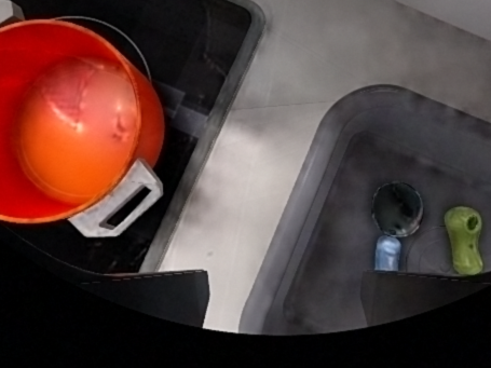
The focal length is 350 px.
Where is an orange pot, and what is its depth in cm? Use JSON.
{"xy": [32, 82], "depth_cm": 17.6}
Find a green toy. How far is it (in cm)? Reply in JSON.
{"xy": [468, 219], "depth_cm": 22.7}
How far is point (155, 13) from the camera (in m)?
0.187
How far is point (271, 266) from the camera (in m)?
0.174
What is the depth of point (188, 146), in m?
0.180
